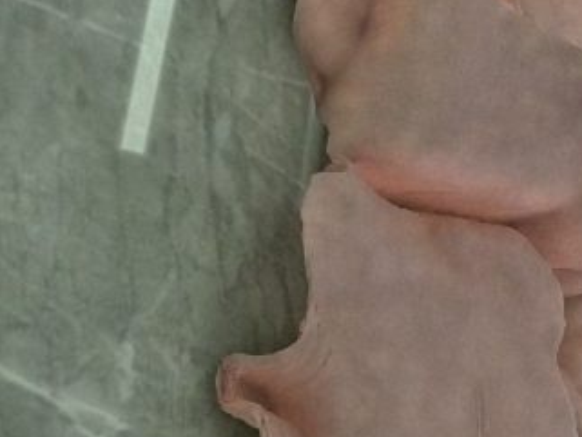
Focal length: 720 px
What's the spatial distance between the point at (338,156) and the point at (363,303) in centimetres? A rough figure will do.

5 cm

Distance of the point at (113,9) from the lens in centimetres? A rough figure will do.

19 cm

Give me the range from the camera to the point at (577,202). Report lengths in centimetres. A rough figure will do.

23 cm

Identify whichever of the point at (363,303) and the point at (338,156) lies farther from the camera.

the point at (338,156)

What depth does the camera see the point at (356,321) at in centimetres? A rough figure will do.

18 cm

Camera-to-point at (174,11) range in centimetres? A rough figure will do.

20 cm

